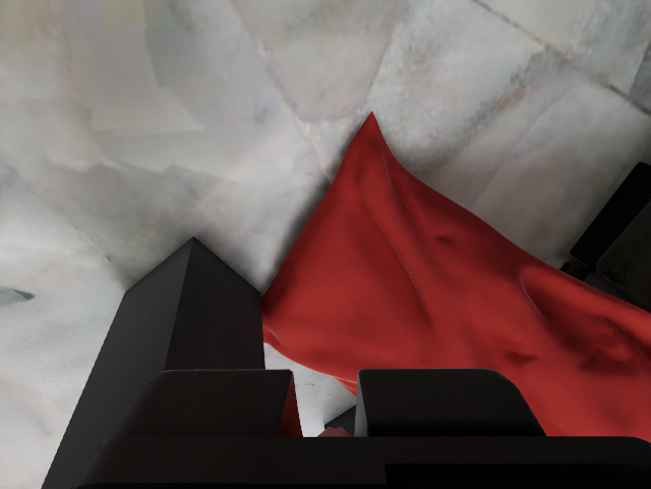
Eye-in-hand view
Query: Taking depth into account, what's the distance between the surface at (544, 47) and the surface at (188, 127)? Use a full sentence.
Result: The Euclidean distance from the surface at (544, 47) to the surface at (188, 127) measures 47.3 cm.
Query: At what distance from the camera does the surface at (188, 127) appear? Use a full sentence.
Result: Along the camera's viewing axis, the surface at (188, 127) is 46.6 cm out.
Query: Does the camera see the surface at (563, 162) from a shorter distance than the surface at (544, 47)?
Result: No.
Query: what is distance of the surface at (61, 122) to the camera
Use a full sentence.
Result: The surface at (61, 122) sits 43.7 cm from the camera.
